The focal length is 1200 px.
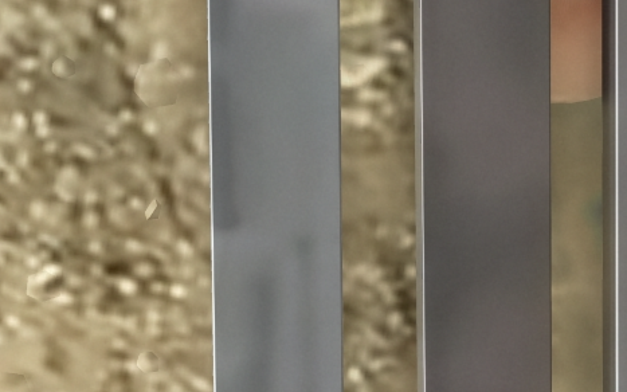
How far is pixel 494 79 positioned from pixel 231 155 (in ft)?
0.167

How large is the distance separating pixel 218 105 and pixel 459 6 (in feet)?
0.159

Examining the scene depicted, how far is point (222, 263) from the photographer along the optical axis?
22.4 centimetres

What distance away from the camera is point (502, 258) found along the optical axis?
8.91 inches

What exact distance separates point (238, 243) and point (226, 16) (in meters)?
0.042

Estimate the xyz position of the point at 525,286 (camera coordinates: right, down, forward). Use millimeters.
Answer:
(40, 17, 227)

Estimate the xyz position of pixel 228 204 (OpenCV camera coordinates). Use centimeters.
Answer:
(-1.6, 0.2, 22.4)

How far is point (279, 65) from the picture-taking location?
22.4 centimetres

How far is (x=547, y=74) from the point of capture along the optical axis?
22.6cm

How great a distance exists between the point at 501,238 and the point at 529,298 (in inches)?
0.50

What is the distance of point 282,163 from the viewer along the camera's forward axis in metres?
0.225

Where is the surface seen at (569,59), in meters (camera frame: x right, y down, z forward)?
(0.050, -0.026, 0.236)

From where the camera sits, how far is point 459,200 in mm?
226

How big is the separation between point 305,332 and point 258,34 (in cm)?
5.6

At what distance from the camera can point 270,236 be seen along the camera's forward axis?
225 millimetres

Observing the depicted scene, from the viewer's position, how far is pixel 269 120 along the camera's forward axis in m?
0.224

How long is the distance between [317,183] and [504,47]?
0.043 metres

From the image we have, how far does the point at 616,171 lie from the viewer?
8.97 inches
